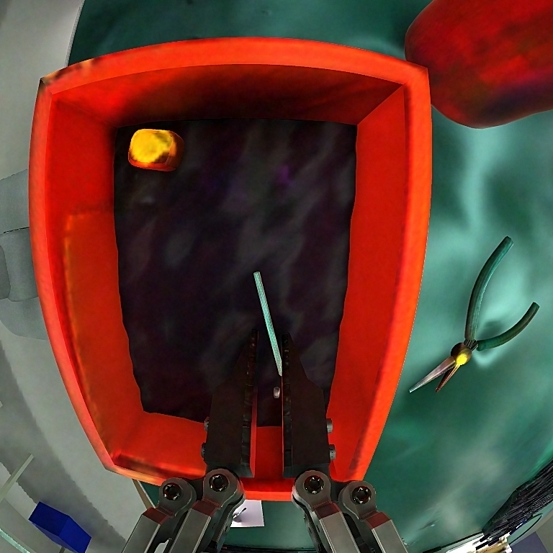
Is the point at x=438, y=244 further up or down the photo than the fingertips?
Up

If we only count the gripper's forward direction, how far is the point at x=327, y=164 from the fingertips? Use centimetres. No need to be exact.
3 centimetres

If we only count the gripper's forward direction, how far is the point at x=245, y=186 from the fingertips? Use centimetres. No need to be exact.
3 centimetres

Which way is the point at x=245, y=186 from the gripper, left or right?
Left

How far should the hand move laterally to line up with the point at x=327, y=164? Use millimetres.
Right: 24 millimetres

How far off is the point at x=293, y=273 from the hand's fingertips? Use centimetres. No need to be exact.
3 centimetres

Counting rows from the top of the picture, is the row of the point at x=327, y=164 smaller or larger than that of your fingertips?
Smaller

